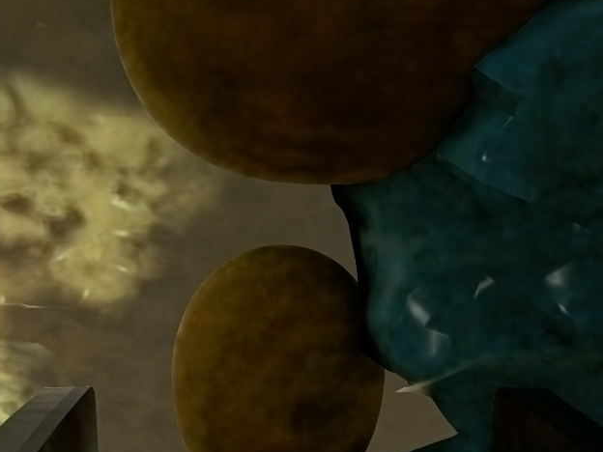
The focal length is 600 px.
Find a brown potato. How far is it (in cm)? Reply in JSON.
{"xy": [264, 393], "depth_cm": 11.1}
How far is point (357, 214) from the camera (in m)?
0.12
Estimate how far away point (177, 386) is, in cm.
12.4
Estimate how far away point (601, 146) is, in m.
0.09
